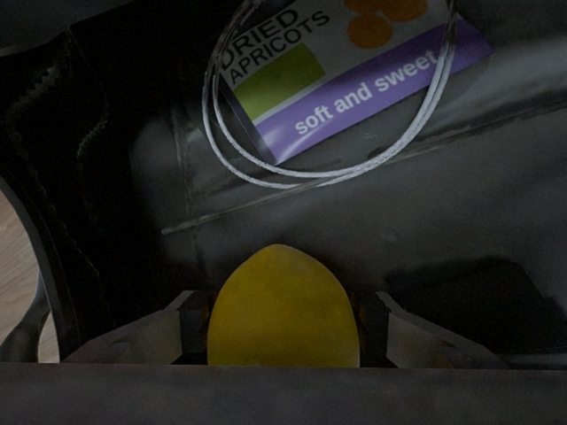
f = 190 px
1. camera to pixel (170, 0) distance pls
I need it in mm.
152 millimeters
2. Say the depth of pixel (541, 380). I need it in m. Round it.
0.04 meters
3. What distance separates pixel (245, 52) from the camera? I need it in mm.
120 millimeters
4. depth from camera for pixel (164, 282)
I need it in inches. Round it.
5 inches
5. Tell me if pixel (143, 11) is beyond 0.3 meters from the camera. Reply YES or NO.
NO
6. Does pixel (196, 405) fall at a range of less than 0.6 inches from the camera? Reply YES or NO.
NO
